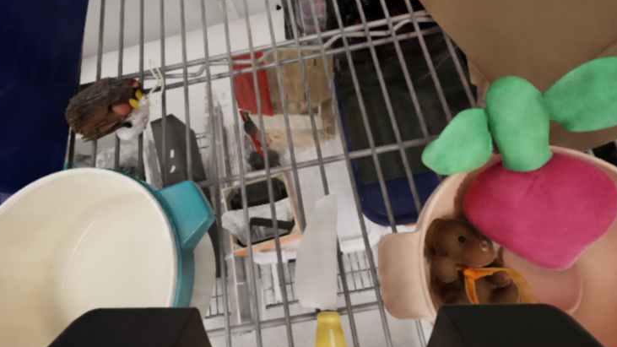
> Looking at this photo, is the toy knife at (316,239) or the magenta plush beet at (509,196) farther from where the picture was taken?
The toy knife.
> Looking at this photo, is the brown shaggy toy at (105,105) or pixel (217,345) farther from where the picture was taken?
Pixel (217,345).
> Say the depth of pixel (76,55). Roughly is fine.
0.25 metres.
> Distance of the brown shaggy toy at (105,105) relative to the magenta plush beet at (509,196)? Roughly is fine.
0.25 metres.
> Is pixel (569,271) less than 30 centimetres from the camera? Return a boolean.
True
